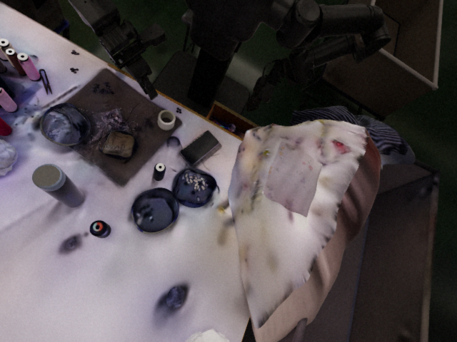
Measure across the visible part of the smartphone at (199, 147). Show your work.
Real size ≈ 7.7 cm
Edge pixels: (193, 140), (205, 155)
Size in the image = √((205 − 193)² + (155 − 140)²) = 19 px
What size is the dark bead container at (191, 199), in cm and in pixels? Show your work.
Real size ≈ 15.5 cm
Edge pixels: (174, 178), (211, 197)
Size in the image = √((211 − 174)² + (197 − 178)²) = 42 px
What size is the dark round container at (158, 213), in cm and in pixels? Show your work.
Real size ≈ 16.0 cm
Edge pixels: (132, 218), (178, 203)
Size in the image = √((178 − 132)² + (218 − 203)²) = 48 px
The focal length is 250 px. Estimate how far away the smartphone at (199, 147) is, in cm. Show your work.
Distance from the camera = focal length × real size ÷ size in the image = 250 × 7.7 ÷ 19 = 101.3 cm
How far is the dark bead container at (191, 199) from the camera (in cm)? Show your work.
Distance from the camera = focal length × real size ÷ size in the image = 250 × 15.5 ÷ 42 = 92.3 cm
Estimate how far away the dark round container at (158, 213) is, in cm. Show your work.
Distance from the camera = focal length × real size ÷ size in the image = 250 × 16.0 ÷ 48 = 83.3 cm
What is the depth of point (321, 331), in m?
1.283
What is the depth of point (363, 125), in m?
1.255
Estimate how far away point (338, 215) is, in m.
0.915
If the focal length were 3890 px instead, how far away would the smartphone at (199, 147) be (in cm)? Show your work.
Distance from the camera = focal length × real size ÷ size in the image = 3890 × 7.7 ÷ 19 = 1576.5 cm
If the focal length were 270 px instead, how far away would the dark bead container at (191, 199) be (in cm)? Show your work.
Distance from the camera = focal length × real size ÷ size in the image = 270 × 15.5 ÷ 42 = 99.6 cm
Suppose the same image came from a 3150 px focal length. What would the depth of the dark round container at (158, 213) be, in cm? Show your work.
Distance from the camera = focal length × real size ÷ size in the image = 3150 × 16.0 ÷ 48 = 1050.0 cm
